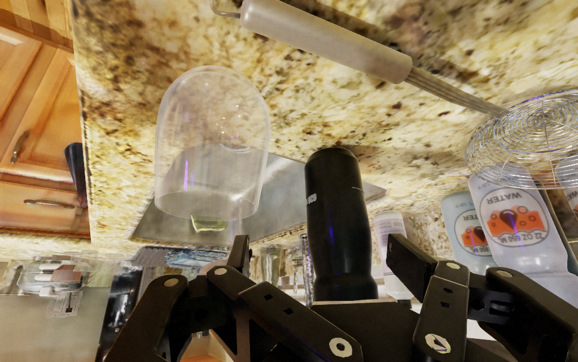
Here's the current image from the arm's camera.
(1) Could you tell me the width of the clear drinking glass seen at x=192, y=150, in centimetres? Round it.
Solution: 7 cm
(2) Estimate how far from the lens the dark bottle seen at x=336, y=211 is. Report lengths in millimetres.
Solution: 264 mm
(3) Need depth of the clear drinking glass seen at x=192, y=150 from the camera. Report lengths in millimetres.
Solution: 146 mm
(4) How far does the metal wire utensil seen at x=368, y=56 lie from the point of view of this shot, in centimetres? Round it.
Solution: 16 cm
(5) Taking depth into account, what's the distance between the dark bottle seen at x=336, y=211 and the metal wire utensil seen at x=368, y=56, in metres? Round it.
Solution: 0.15 m
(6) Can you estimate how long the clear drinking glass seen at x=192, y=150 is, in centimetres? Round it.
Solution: 12 cm
